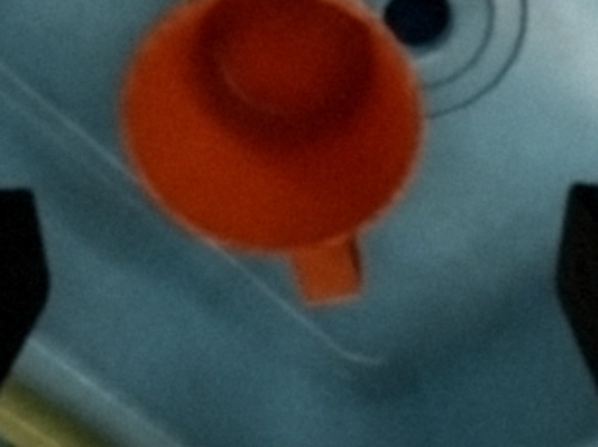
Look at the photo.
the orange cup at column 217, row 107 ahead of fingertips along the tool axis (centimetres): 4.6
the spot at column 337, row 387 ahead of fingertips along the tool axis (centimetres): 4.6
sideways move to the orange cup at column 217, row 107 (centimetres): left 2.2
pre-approach fingertip alignment for the spot at column 337, row 387 (centimetres): right 0.6 and down 8.9
